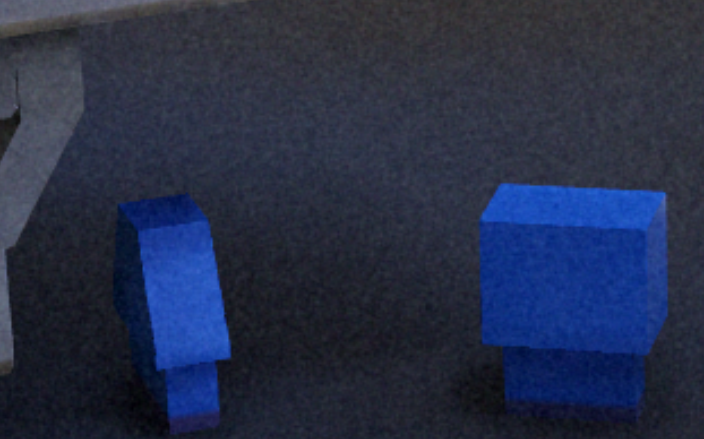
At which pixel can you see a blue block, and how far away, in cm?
(159,306), 56.6 cm

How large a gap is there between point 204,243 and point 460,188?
0.084m

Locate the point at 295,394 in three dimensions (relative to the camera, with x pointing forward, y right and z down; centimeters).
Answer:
(58.2, -0.7, 2.2)

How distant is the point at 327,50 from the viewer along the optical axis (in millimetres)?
699

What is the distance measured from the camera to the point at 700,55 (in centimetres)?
69.0

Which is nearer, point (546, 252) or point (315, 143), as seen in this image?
point (546, 252)

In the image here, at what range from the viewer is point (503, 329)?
0.567m

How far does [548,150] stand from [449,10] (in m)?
0.062

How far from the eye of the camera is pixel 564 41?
0.698 metres

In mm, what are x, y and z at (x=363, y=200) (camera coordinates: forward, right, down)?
(642, 2, -3)

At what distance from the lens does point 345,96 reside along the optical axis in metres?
0.680

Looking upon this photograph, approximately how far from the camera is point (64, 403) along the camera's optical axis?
22.91 inches

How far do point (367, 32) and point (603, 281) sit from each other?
0.498 feet

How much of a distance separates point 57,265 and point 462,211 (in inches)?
2.24

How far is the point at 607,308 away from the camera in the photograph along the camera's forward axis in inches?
22.13

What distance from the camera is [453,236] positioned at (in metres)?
0.628

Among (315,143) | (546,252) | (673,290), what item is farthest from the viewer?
(315,143)
